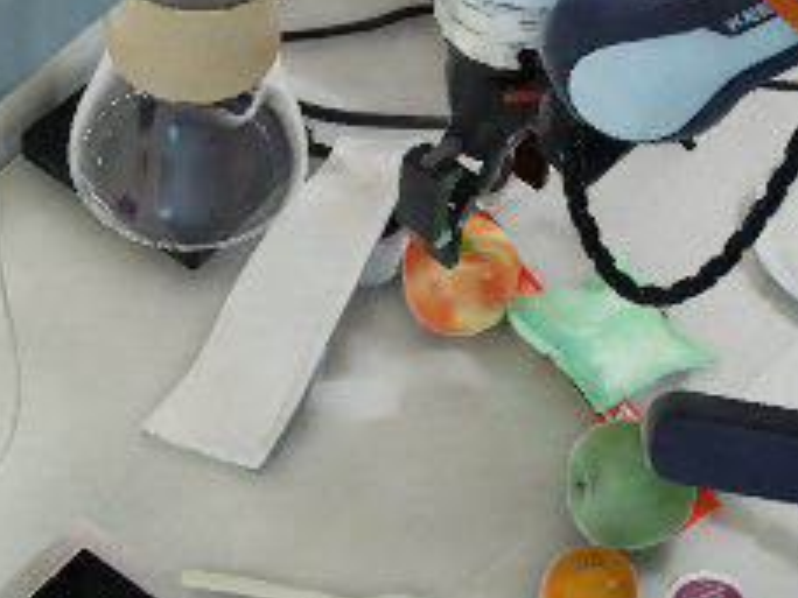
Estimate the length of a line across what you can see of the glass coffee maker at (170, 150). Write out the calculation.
Real size ≈ 13.7 cm
Edge pixels: (70, 148), (307, 153)
Size in the image = √((307 - 70)² + (153 - 148)²) = 237 px
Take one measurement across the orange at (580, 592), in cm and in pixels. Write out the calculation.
Real size ≈ 5.0 cm
Edge pixels: (543, 592), (636, 592)
Size in the image = 636 - 543 = 93 px
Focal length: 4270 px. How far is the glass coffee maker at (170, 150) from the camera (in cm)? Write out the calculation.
Distance from the camera = focal length · real size / size in the image = 4270 · 13.7 / 237 = 246.8 cm
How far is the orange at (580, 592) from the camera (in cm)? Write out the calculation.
Distance from the camera = focal length · real size / size in the image = 4270 · 5.0 / 93 = 229.6 cm
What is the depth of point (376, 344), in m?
2.463
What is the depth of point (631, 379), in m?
2.417
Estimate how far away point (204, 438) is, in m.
2.407
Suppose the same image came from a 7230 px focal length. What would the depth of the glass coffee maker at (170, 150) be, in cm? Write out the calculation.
Distance from the camera = focal length · real size / size in the image = 7230 · 13.7 / 237 = 417.9 cm
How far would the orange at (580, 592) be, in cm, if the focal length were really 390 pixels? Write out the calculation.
Distance from the camera = focal length · real size / size in the image = 390 · 5.0 / 93 = 21.0 cm
